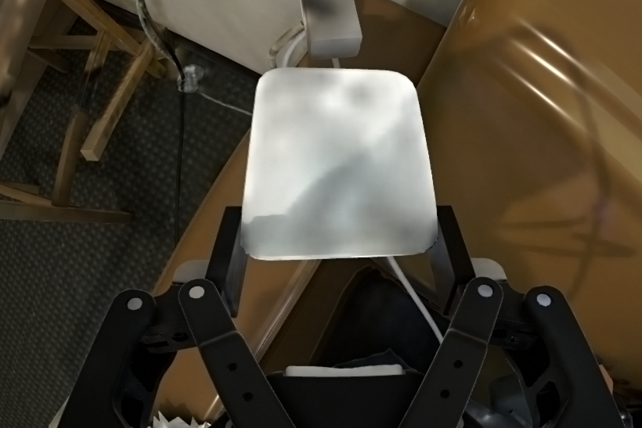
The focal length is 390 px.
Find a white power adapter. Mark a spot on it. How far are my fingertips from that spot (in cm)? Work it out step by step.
Where the fingertips would meet: pixel (338, 213), depth ~ 15.7 cm
White power adapter: pixel (310, 167), depth ~ 14.4 cm
Forward = object depth - fingertip depth = 14.4 - 15.7 = -1.3 cm
Right of the fingertips ~ -1.1 cm
Down from the fingertips ~ -1.8 cm
Straight-line distance = sqrt(forward**2 + right**2 + down**2) = sqrt((-1.3)**2 + (-1.1)**2 + (-1.8)**2) = 2.5 cm
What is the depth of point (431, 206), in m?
0.139
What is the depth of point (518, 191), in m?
0.175
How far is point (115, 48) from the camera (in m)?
0.819
